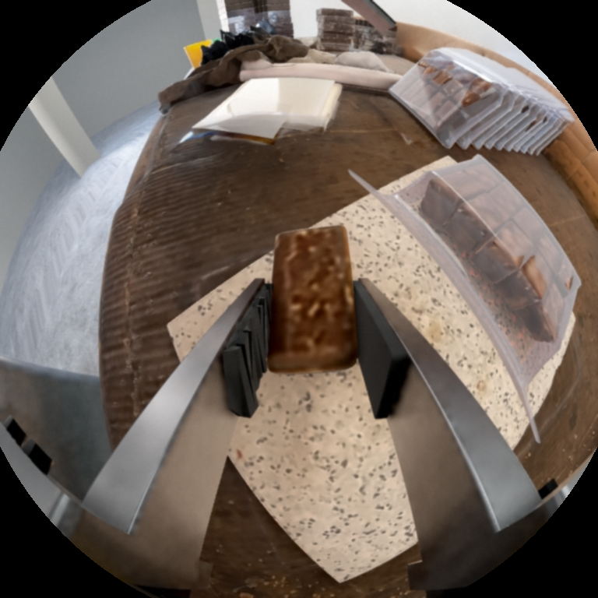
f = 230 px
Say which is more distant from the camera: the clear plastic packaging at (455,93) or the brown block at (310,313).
The clear plastic packaging.
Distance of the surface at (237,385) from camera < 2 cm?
No.
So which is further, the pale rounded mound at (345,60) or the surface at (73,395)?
The pale rounded mound at (345,60).
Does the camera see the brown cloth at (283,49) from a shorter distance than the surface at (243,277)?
No.
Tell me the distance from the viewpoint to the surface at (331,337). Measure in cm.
Around 7.1 cm.
